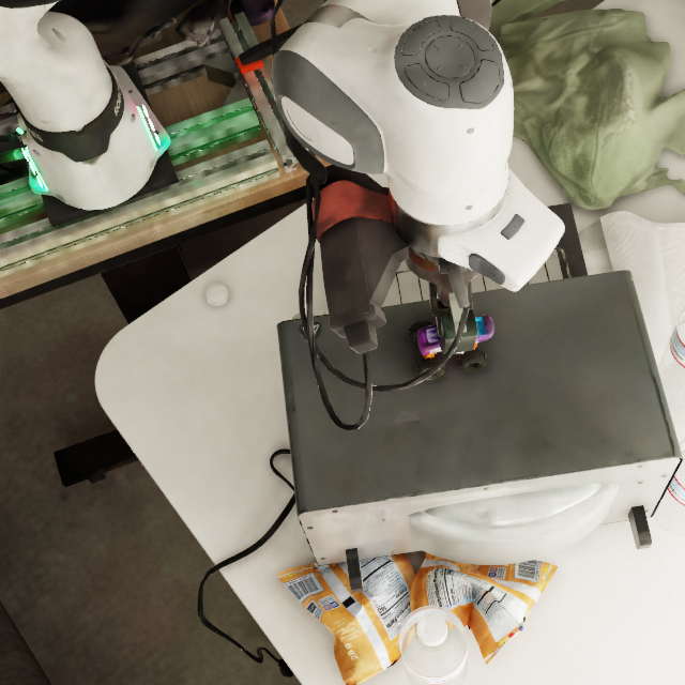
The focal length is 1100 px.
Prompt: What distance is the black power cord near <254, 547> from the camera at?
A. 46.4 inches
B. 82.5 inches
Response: A. 46.4 inches

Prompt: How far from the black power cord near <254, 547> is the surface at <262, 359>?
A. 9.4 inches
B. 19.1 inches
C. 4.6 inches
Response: A. 9.4 inches

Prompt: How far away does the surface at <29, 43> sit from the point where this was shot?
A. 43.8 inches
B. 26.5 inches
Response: A. 43.8 inches

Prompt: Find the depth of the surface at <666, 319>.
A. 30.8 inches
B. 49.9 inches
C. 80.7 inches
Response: B. 49.9 inches

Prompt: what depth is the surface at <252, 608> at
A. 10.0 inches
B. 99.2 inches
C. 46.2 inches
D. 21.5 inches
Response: C. 46.2 inches

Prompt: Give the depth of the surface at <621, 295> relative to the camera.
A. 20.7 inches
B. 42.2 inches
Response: B. 42.2 inches

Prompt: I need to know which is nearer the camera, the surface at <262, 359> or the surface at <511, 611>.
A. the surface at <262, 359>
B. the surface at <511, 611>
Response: B. the surface at <511, 611>

